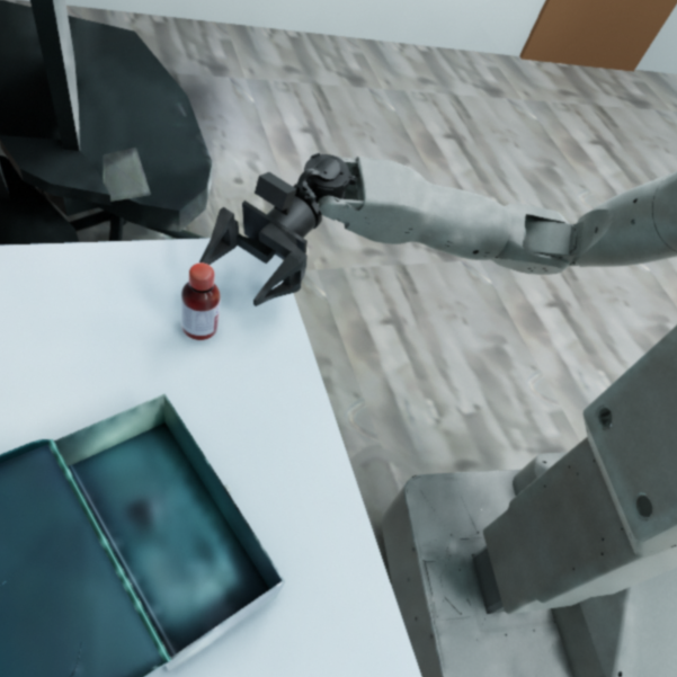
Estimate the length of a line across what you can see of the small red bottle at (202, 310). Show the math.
Physical size ≈ 4.6 cm
Opposite edges: (181, 310), (219, 310)
Size in pixels = 219 − 181 = 38 px
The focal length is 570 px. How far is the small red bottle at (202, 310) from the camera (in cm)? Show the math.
Depth = focal length × physical size / size in pixels = 570 × 4.6 / 38 = 69.0 cm
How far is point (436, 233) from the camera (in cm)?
89.8
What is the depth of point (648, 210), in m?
0.78
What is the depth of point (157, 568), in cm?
58.1
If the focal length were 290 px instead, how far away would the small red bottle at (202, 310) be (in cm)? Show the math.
Depth = focal length × physical size / size in pixels = 290 × 4.6 / 38 = 35.1 cm
